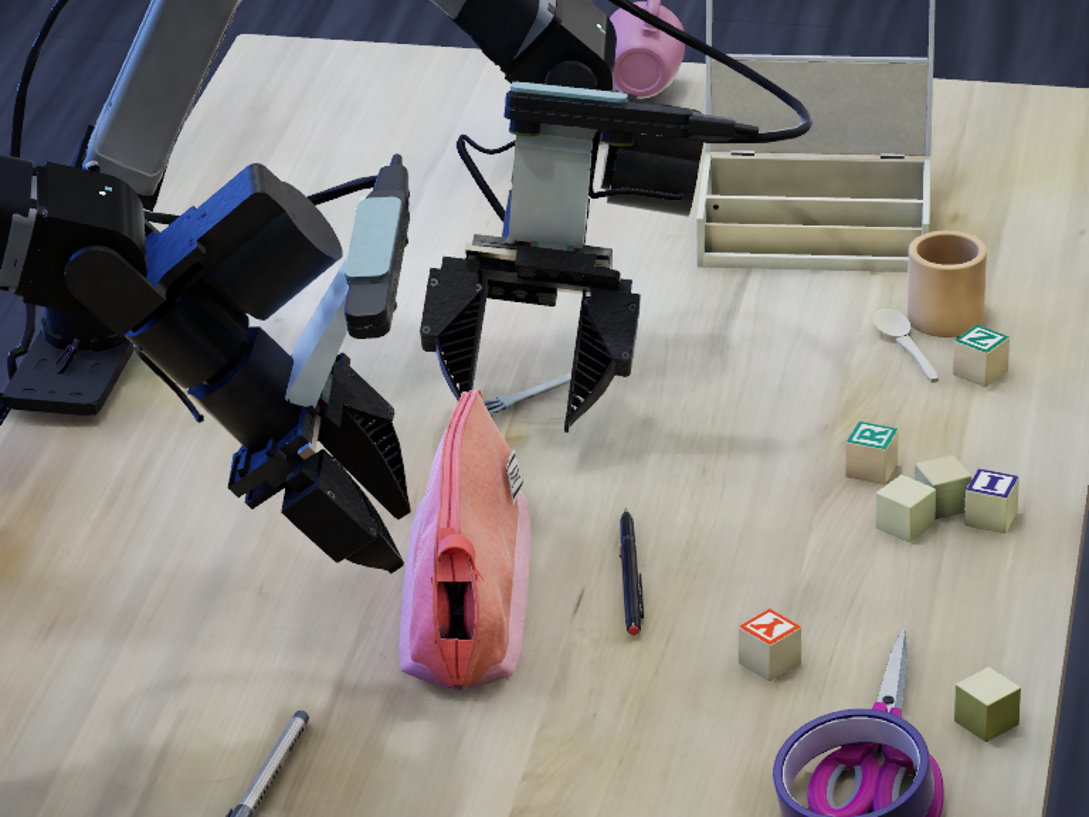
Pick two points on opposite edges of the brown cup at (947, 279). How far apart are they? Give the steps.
Real span ≈ 7.8 cm
Endpoints: (947, 231), (947, 337)
Span in the image = 337 - 231 = 106 px
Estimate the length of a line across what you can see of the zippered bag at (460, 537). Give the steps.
Real span ≈ 8.1 cm
Endpoints: (411, 532), (530, 546)
Span in the image = √((530 - 411)² + (546 - 532)²) = 120 px
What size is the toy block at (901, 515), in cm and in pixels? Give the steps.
Real span ≈ 4.0 cm
Endpoints: (893, 535), (917, 481)
Span in the image = √((917 - 893)² + (535 - 481)²) = 59 px
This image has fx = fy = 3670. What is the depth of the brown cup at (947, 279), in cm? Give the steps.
Depth = focal length · real span / span in the image = 3670 · 7.8 / 106 = 270.1 cm
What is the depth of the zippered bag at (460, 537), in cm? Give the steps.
Depth = focal length · real span / span in the image = 3670 · 8.1 / 120 = 247.7 cm
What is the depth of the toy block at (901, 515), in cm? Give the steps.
Depth = focal length · real span / span in the image = 3670 · 4.0 / 59 = 248.8 cm
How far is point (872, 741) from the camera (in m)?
2.214
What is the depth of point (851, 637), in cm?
234.1
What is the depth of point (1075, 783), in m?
3.655
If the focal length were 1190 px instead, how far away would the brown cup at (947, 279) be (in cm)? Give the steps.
Depth = focal length · real span / span in the image = 1190 · 7.8 / 106 = 87.6 cm
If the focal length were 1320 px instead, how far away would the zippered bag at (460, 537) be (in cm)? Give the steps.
Depth = focal length · real span / span in the image = 1320 · 8.1 / 120 = 89.1 cm
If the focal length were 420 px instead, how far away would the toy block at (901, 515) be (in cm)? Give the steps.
Depth = focal length · real span / span in the image = 420 · 4.0 / 59 = 28.5 cm
